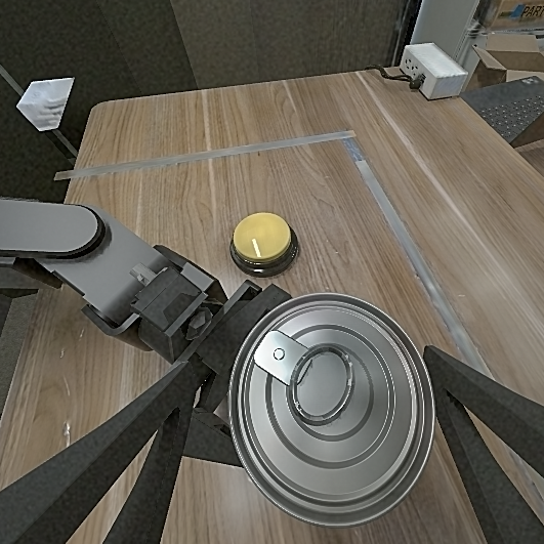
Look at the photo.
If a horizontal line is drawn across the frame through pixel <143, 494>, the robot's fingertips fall above it.
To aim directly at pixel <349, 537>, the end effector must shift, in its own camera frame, down.
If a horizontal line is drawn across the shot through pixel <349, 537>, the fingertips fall above it.
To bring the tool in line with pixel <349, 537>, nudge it right.
